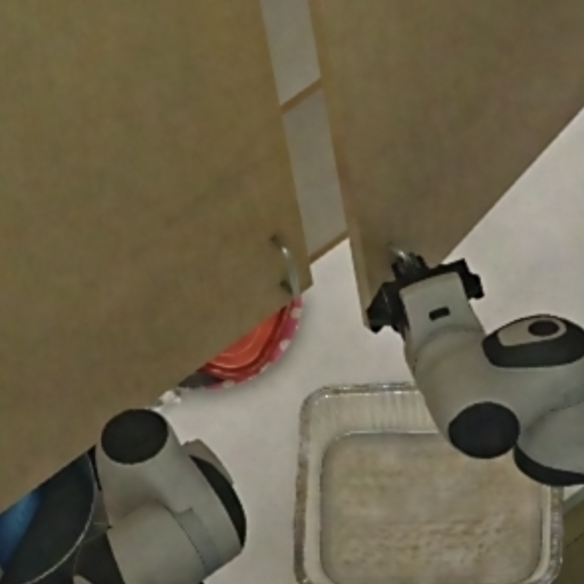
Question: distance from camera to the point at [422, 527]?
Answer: 4.83 metres from the camera.

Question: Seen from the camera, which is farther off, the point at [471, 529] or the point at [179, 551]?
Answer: The point at [471, 529] is more distant.

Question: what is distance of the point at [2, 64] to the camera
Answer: About 3.90 metres from the camera.

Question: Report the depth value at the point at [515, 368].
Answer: Its depth is about 4.23 metres.

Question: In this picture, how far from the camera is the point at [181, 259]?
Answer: The depth is 4.39 metres.

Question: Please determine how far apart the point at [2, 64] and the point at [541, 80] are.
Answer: I get 0.85 metres.

